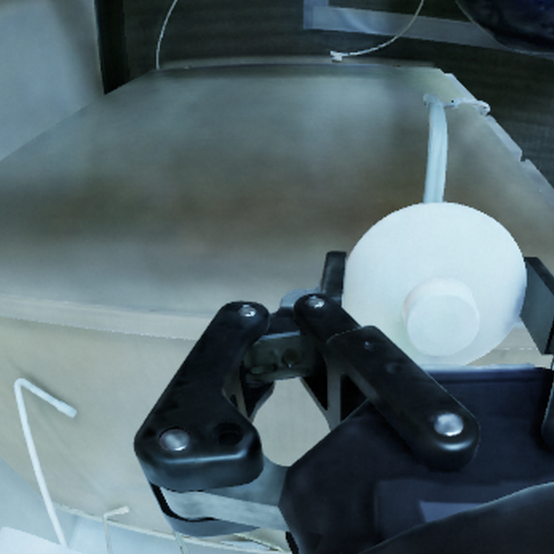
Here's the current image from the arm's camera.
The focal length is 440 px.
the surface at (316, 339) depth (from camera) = 10.6 centimetres.
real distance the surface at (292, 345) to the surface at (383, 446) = 4.7 centimetres.
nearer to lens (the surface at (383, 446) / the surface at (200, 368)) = The surface at (383, 446).
